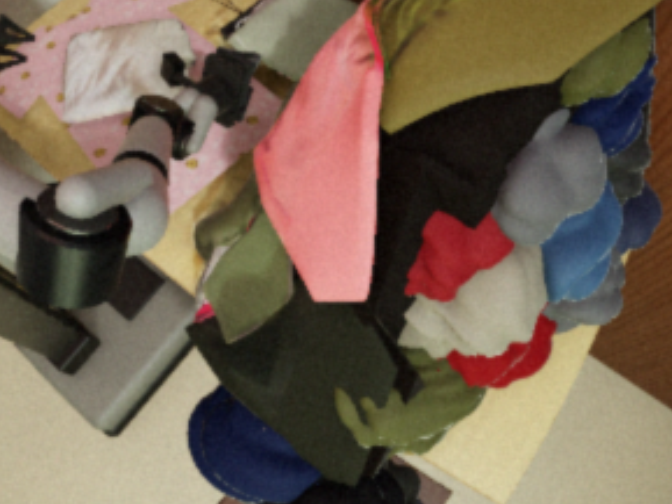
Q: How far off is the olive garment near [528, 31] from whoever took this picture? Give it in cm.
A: 51.6 centimeters
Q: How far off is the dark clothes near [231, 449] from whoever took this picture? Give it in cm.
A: 71.6 centimeters
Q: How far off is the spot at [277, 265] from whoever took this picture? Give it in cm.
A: 66.6 centimeters
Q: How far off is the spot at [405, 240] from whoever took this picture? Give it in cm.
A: 57.8 centimeters
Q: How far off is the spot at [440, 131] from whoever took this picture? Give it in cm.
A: 56.2 centimeters
